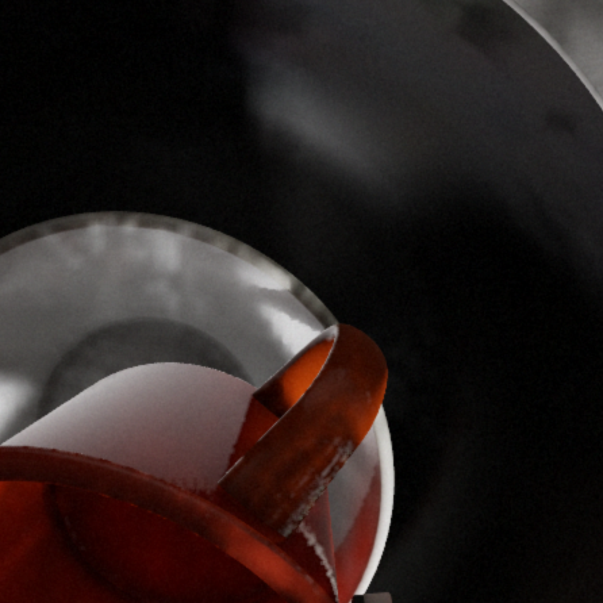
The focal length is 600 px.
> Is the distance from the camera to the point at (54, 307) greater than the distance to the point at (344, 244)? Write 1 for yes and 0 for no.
0
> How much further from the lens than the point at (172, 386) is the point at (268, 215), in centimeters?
8.5
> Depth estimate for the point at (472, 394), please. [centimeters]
21.5
